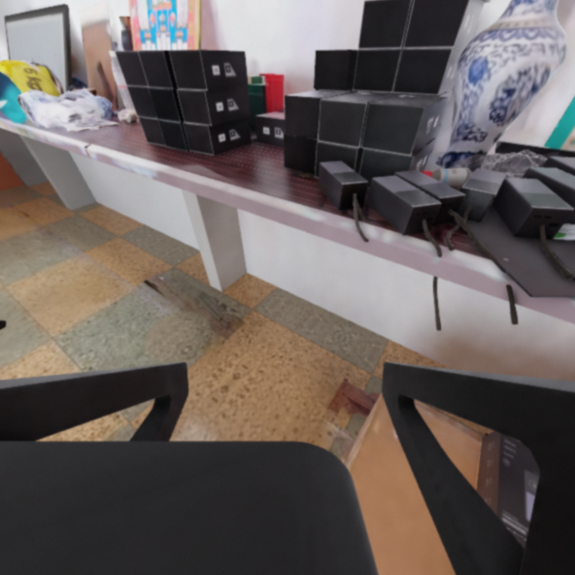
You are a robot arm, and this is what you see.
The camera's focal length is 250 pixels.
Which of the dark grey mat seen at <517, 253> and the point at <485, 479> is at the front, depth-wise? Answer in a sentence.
Comparing the dark grey mat seen at <517, 253> and the point at <485, 479>, the smaller distance from the camera belongs to the dark grey mat seen at <517, 253>.
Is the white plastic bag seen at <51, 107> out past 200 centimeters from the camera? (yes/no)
No
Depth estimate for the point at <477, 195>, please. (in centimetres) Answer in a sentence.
The point at <477, 195> appears at a camera distance of 40.7 centimeters.
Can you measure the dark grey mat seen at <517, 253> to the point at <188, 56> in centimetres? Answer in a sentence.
The dark grey mat seen at <517, 253> and the point at <188, 56> sit about 80.8 centimeters from each other.
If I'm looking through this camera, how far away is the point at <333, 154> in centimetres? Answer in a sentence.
The point at <333, 154> sits 55.1 centimeters from the camera.
